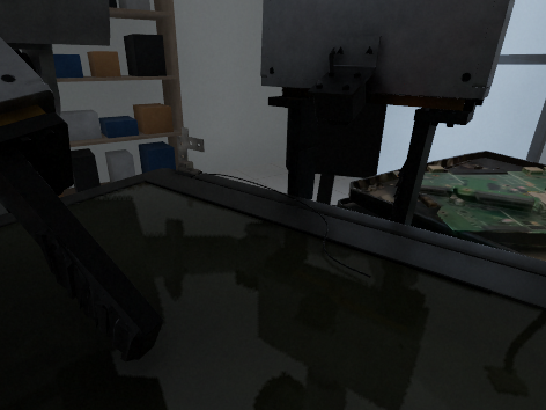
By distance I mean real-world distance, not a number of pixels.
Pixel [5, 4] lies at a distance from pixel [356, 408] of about 0.523 m.
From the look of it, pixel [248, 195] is 0.271 m from the camera.
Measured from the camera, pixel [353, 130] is 1.400 m away.
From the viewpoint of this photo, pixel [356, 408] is 0.109 m away.
